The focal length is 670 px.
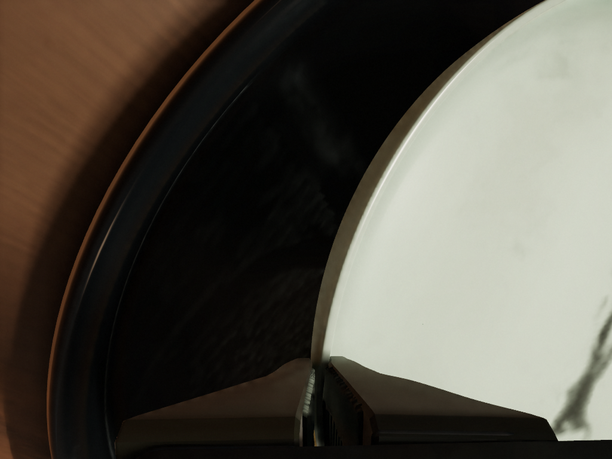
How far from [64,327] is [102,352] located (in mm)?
23

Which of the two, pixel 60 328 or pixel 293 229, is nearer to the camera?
pixel 60 328

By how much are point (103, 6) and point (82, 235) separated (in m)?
0.066

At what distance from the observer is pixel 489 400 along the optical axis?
0.196m

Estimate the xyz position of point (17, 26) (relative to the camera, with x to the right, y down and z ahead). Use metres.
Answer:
(-0.069, -0.049, 0.160)

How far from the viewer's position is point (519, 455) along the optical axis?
71 millimetres

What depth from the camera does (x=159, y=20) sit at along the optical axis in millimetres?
174

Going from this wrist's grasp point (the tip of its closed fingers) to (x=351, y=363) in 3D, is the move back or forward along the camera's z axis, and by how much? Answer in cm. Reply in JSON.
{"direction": "back", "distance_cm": 2.1}

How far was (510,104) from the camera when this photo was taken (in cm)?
17.2

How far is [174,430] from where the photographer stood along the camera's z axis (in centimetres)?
7.5

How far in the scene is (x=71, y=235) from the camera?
19.5cm

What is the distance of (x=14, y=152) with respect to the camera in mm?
175

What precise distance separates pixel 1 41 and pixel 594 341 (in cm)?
19.0

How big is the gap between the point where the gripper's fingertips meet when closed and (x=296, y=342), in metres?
0.100

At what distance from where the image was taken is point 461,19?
0.209 m

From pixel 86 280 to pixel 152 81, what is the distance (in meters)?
0.056

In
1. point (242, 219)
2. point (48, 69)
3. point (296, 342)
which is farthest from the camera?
point (296, 342)

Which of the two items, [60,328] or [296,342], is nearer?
[60,328]

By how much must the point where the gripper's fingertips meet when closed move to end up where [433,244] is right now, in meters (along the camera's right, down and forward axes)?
(0.030, -0.032, 0.020)

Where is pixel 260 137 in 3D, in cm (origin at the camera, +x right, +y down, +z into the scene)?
(-1.4, -2.8, 20.0)

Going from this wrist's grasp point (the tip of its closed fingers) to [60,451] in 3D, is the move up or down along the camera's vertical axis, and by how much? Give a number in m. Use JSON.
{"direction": "down", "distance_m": 0.031}

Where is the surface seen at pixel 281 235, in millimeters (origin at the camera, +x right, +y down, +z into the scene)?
(-8, 2, 222)

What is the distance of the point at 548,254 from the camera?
0.631 ft

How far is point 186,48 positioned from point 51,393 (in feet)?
0.344

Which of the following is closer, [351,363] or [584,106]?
[351,363]

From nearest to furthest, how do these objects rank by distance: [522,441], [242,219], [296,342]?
[522,441] < [242,219] < [296,342]

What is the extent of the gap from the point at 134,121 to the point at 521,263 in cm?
11.5
